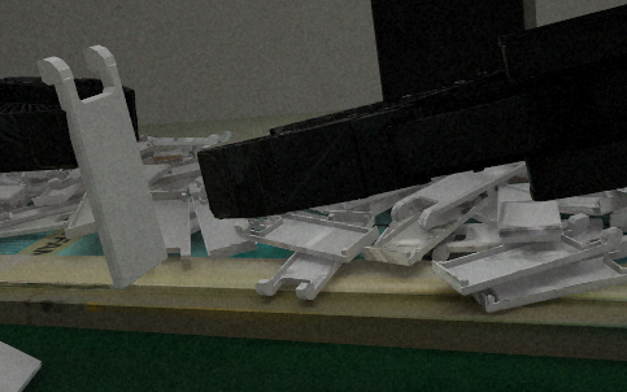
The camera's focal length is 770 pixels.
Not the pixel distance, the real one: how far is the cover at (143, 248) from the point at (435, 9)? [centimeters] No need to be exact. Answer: The 3D distance between the cover at (143, 248) and the point at (435, 9) comes to 49 centimeters.
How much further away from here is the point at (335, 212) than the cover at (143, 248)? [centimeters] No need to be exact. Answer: Along the viewing axis, the point at (335, 212) lies beyond the cover at (143, 248) by 21 centimeters.
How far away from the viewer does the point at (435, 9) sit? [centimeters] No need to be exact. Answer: In camera coordinates, the point at (435, 9) has a depth of 76 centimeters.
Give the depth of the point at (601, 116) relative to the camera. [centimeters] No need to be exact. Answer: The depth of the point at (601, 116) is 24 centimeters.
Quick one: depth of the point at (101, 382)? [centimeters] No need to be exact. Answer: The point at (101, 382) lies at roughly 47 centimeters from the camera.
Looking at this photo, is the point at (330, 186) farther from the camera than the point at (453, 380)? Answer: no
